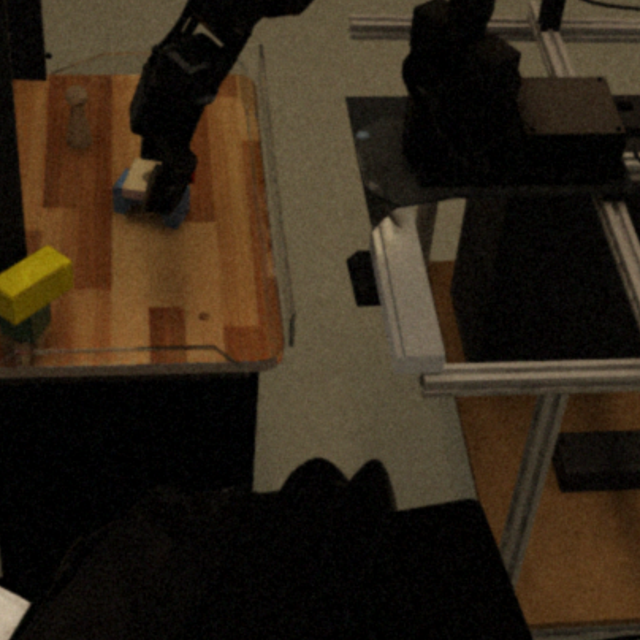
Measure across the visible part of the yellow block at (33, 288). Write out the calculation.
Physical span ≈ 3.8 cm
Opposite edges: (16, 263), (45, 305)
Apparent span = √((45 - 16)² + (305 - 263)²) = 51 px
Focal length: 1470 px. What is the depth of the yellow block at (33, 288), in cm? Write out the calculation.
Distance from the camera = focal length · physical span / apparent span = 1470 · 3.8 / 51 = 109.5 cm
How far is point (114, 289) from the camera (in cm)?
121.9
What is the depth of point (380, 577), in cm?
109.9
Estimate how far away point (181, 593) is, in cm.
101.7
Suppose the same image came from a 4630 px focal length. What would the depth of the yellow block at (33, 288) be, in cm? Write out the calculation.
Distance from the camera = focal length · physical span / apparent span = 4630 · 3.8 / 51 = 345.0 cm
